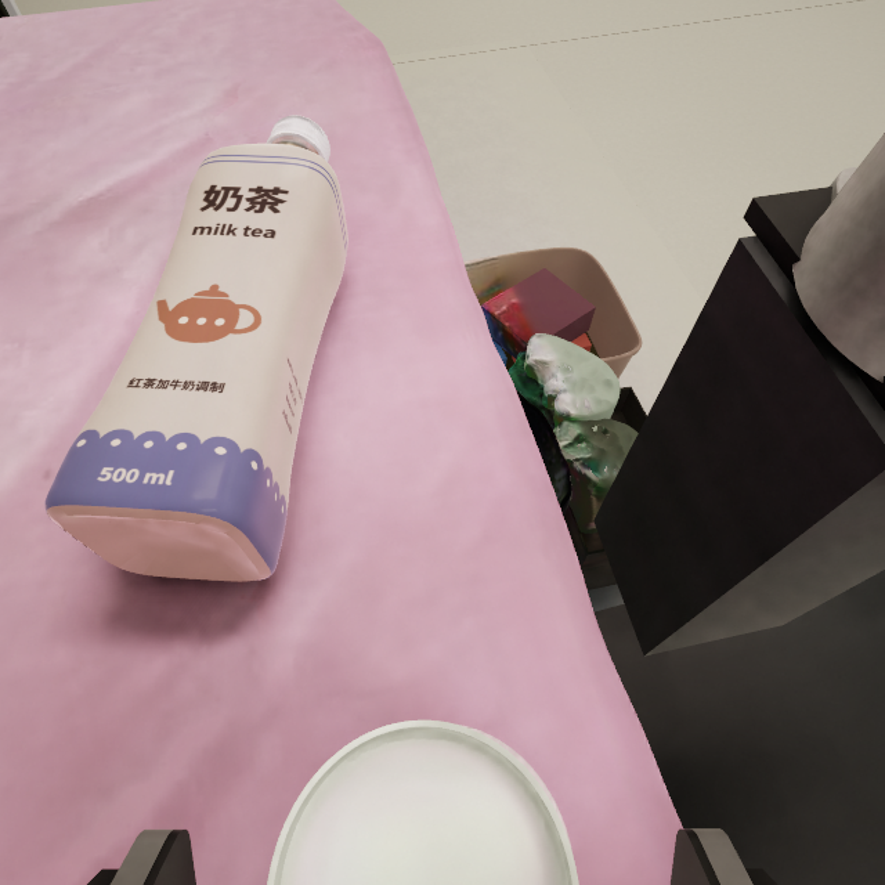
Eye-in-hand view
to point at the milk tea bottle at x=239, y=317 how must the gripper move in left right and up down
(A) right 2.7 inches, then down 3.5 inches (B) left 2.7 inches, then down 3.5 inches (C) right 2.7 inches, then up 3.5 inches (D) left 2.7 inches, then up 3.5 inches
Answer: D
Advance the TCP 7 inches along its approach direction: would it remain short of the milk tea bottle at x=239, y=317?
(A) Yes (B) No
Answer: B
to point at the spot at x=82, y=144 how must the gripper move in left right and up down
(A) left 8.5 inches, then down 7.2 inches (B) right 8.5 inches, then up 7.2 inches (C) right 8.5 inches, then down 7.2 inches (D) left 8.5 inches, then up 7.2 inches
Answer: D
The spot at x=170, y=714: nearer than 3 inches to the end effector's fingertips?
(A) Yes (B) No
Answer: B
